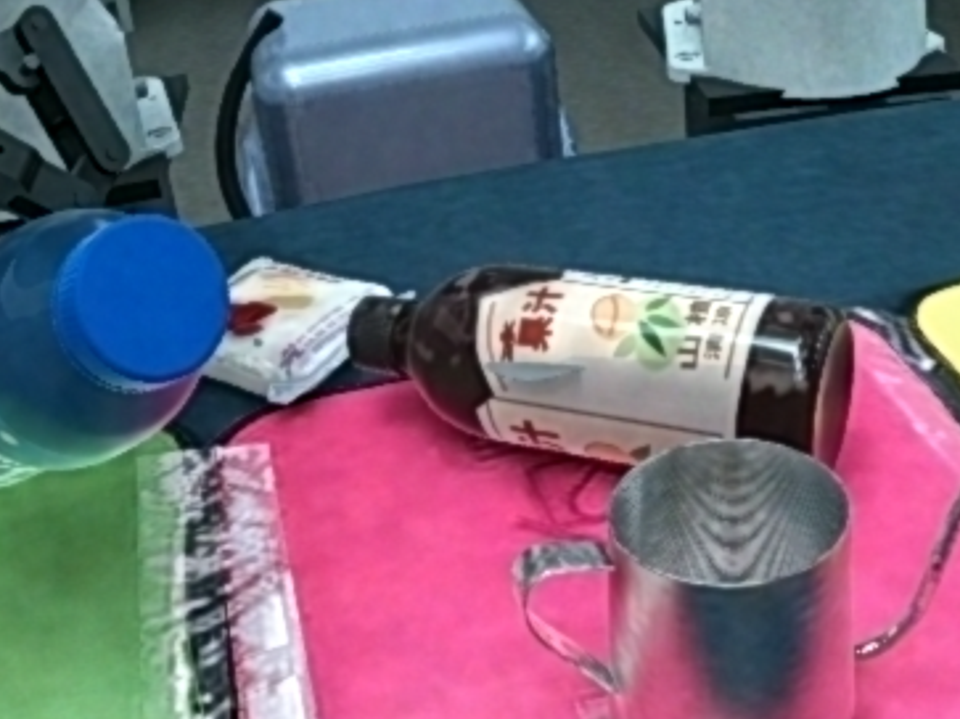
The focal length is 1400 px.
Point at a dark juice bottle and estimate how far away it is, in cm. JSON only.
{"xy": [675, 389], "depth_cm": 46.9}
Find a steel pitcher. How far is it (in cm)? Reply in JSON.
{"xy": [733, 662], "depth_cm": 35.3}
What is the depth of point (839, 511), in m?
0.38
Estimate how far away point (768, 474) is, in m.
0.40
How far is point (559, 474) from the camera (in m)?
0.52
